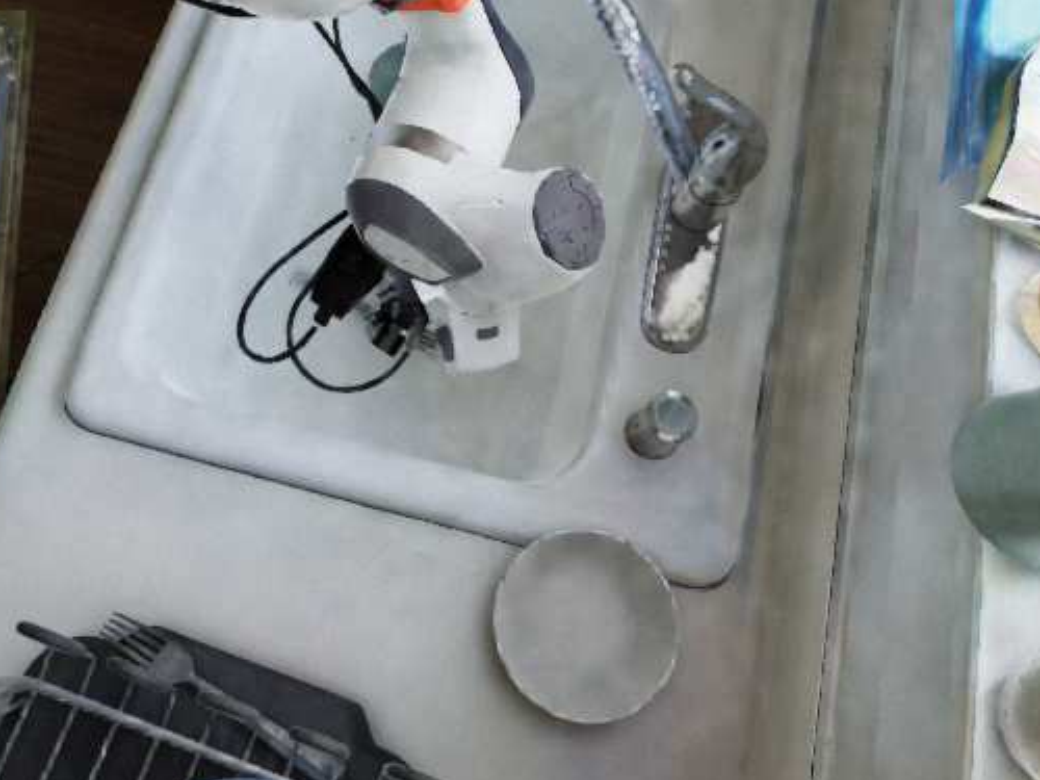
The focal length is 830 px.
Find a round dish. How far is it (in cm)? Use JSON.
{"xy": [587, 620], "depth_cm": 63.9}
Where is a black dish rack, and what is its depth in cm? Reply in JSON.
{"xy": [78, 756], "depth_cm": 58.9}
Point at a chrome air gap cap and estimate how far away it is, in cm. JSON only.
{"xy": [654, 423], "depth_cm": 62.7}
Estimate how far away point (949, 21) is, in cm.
58.7
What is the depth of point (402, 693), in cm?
62.6
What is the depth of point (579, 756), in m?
0.62
